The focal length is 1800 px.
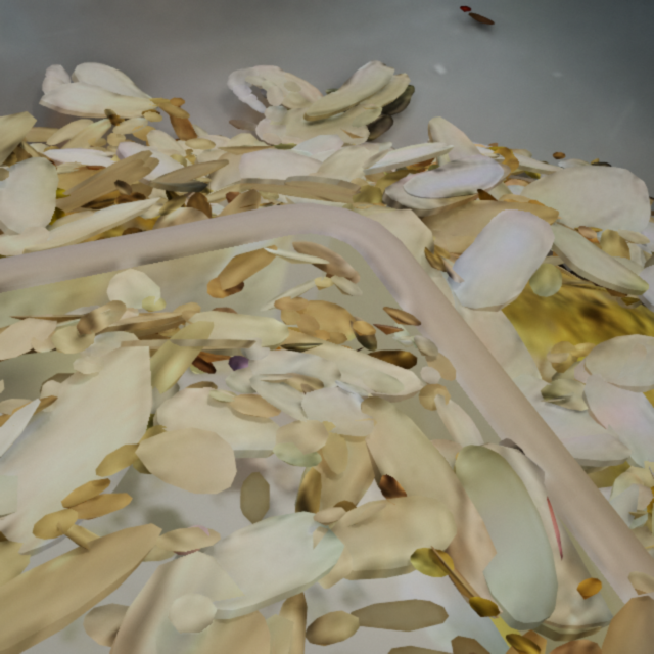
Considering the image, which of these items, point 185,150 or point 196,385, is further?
point 185,150

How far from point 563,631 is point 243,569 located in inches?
2.65

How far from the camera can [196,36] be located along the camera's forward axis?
2.401 ft

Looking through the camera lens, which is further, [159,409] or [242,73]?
[242,73]

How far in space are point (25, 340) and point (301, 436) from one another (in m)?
0.069

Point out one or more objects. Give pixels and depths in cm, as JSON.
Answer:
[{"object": "dried slice", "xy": [39, 588], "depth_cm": 33.3}]

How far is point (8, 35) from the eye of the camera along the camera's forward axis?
736mm

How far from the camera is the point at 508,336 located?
0.466 m

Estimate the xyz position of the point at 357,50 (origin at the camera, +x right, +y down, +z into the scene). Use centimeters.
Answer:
(1.2, -11.1, 72.2)

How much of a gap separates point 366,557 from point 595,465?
0.329 ft

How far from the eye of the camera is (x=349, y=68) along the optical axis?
2.340 ft

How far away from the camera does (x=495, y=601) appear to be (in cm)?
35.9

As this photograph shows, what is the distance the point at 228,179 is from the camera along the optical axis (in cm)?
53.9

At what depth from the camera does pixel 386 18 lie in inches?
29.00

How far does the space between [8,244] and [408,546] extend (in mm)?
171

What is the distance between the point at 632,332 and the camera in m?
0.500

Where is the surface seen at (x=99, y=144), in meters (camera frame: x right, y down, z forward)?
(-0.083, -0.067, 0.658)

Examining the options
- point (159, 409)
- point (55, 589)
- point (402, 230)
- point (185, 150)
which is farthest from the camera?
point (185, 150)
